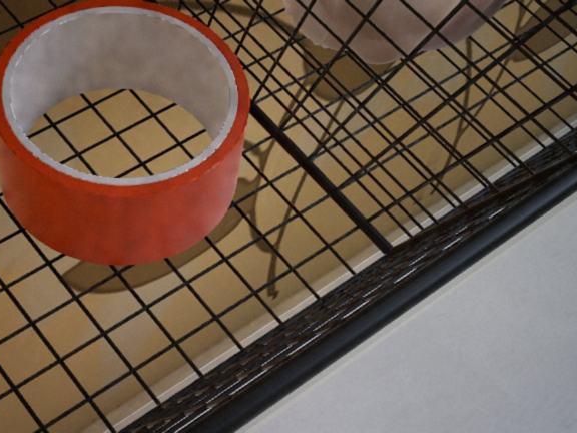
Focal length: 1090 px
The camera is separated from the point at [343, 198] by 0.23 metres.
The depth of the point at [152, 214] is 0.20 metres.
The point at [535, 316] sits 0.59 metres from the camera.
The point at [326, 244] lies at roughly 0.22 metres from the camera.
